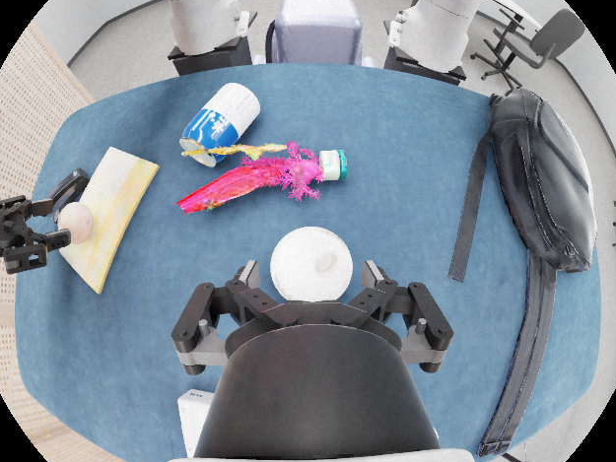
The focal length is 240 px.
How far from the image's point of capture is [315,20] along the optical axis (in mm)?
389

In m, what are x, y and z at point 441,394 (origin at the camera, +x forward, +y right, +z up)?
(0.221, 0.170, -0.208)

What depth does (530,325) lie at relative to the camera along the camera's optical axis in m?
0.23

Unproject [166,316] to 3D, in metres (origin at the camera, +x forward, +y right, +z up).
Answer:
(0.244, -0.174, -0.105)

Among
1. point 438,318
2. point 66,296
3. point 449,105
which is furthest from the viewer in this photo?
point 449,105

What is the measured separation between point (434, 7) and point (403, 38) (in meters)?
0.11

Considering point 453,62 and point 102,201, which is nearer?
point 102,201

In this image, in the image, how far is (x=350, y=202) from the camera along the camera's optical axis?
0.29m

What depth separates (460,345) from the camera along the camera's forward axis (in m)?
0.24

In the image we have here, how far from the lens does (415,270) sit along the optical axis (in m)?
0.27

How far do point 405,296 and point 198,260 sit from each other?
23.0cm

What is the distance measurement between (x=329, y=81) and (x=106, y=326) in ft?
1.69

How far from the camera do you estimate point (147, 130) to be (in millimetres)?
321

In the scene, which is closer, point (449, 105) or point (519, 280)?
point (519, 280)

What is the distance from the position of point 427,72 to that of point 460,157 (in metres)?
0.23

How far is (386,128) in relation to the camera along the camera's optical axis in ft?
1.05

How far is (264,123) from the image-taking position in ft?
1.05
